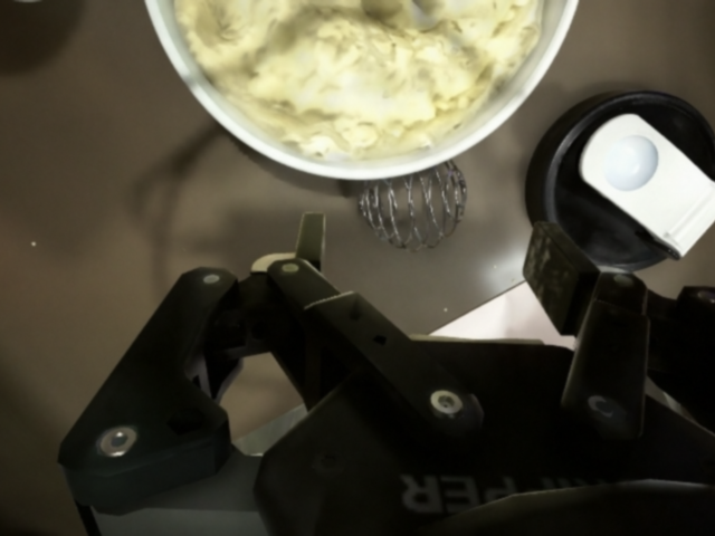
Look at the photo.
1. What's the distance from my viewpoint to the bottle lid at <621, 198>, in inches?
8.4 inches
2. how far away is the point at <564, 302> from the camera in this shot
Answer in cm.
13.6 centimetres
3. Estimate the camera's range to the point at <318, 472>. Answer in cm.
6.9 centimetres
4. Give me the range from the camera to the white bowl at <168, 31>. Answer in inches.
6.8 inches
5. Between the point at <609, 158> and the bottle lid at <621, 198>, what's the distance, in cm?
1.9 centimetres
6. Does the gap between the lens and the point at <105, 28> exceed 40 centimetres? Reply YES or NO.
NO
